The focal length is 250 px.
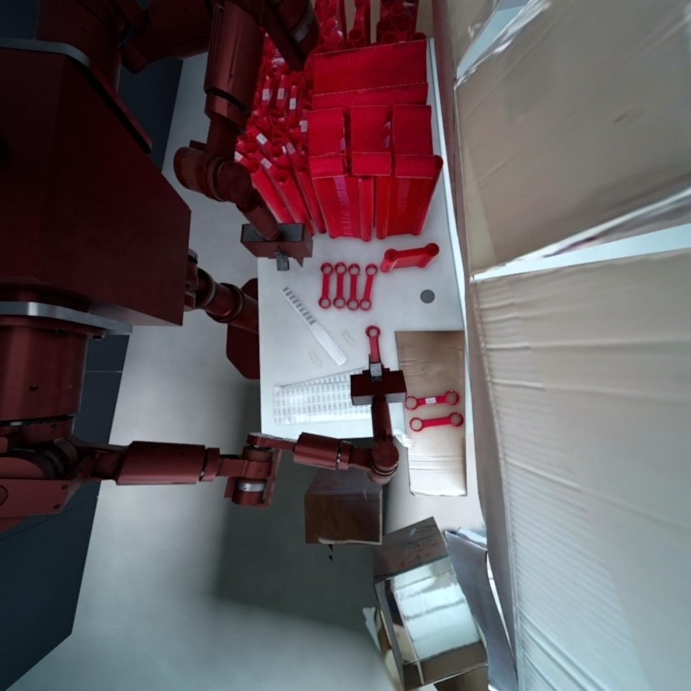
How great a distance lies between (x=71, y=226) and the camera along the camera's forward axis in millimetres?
322

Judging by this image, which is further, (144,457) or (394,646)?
(394,646)

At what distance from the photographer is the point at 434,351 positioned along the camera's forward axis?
0.758m

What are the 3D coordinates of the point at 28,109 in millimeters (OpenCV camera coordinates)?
(-377, -281, 301)

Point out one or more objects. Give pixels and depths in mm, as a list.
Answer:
- white barcode label strip [333,353]: 794 mm
- flat brown cardboard sheet [434,466]: 726 mm

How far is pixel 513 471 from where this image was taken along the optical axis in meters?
0.268

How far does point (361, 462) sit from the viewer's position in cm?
55.3

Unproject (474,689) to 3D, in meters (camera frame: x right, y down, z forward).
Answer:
(0.507, 1.359, 0.997)

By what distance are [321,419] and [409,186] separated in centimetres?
67.6

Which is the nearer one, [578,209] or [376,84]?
[578,209]

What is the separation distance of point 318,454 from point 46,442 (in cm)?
41.5

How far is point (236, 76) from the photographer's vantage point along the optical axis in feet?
1.136

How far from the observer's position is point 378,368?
2.171 ft

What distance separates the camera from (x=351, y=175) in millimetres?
578

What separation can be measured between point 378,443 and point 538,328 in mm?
400

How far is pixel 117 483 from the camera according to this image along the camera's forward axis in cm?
42.2

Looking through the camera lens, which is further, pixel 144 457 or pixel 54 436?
pixel 144 457

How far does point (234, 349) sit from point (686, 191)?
1.473 meters
